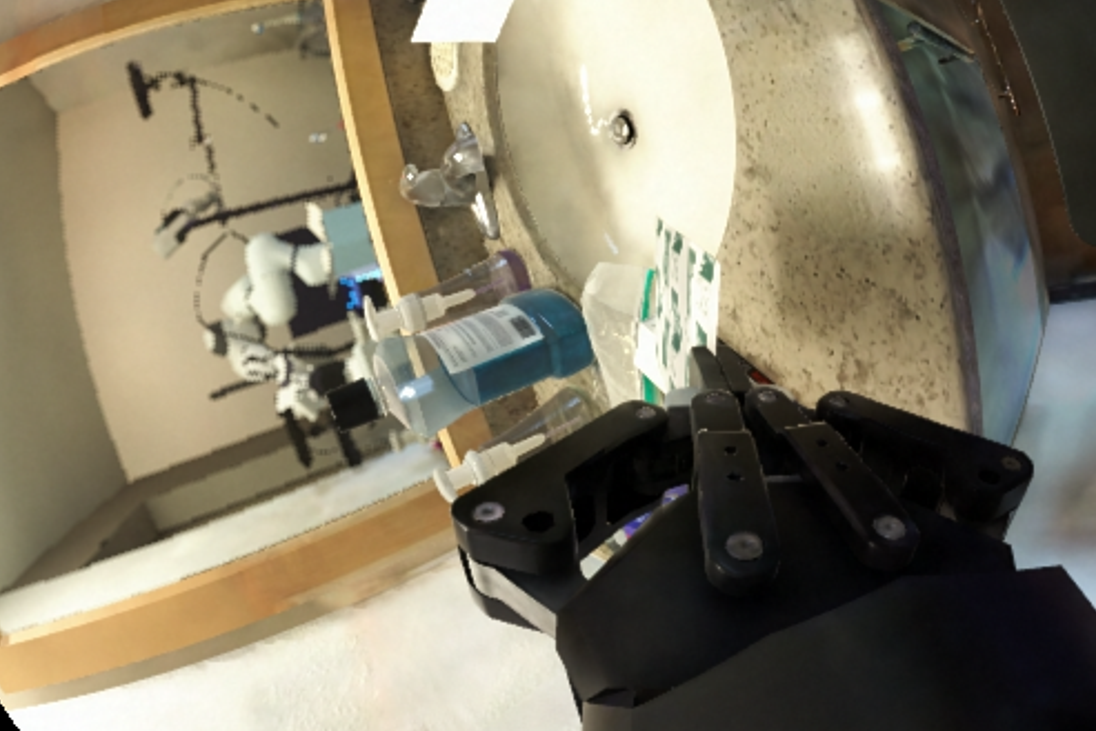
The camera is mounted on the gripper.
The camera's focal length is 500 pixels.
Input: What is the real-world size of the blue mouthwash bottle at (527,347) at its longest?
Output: Approximately 8.5 inches.
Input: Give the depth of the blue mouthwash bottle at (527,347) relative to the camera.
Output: 18.6 inches or so.
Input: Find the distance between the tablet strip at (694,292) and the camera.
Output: Roughly 7.0 inches.
